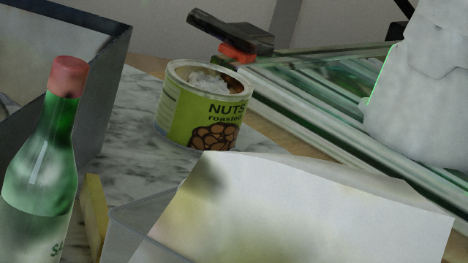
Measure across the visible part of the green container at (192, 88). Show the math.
True span ≈ 8.2 cm
Edge pixels: (160, 95), (243, 118)
Apparent span = sqrt((243 - 160)^2 + (118 - 95)^2) = 86 px
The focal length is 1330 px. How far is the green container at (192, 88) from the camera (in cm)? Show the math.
Distance from the camera = focal length * true span / apparent span = 1330 * 8.2 / 86 = 126.8 cm
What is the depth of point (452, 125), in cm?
135.4
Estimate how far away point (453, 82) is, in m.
1.342
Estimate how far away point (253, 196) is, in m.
0.730
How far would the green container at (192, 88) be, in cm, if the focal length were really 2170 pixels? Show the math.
Distance from the camera = focal length * true span / apparent span = 2170 * 8.2 / 86 = 206.9 cm
